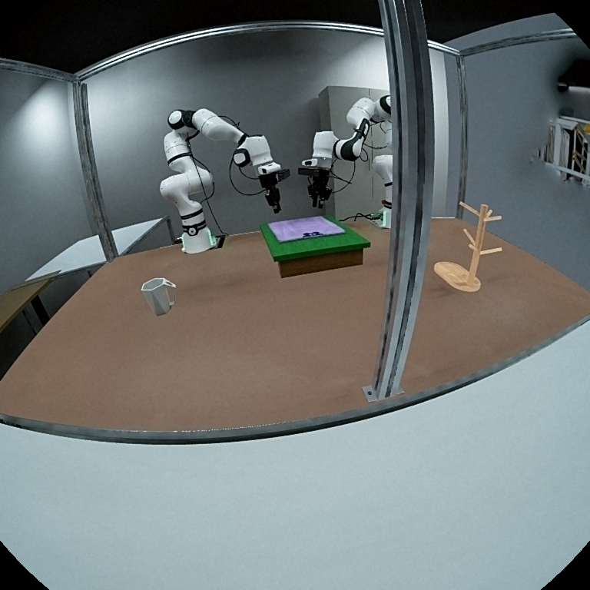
nearest pick (the folded purple cloth near (300, 225), the grey cup near (151, 293)): The grey cup.
nearest pick (the wooden rack near (462, 283), the board near (343, 256)): The wooden rack.
nearest pick (the spot at pixel (385, 108), the spot at pixel (343, 100)): The spot at pixel (385, 108).
nearest pick (the spot at pixel (170, 187), the spot at pixel (329, 129)): The spot at pixel (170, 187).
nearest pick (the spot at pixel (414, 159), the spot at pixel (277, 210)): The spot at pixel (414, 159).
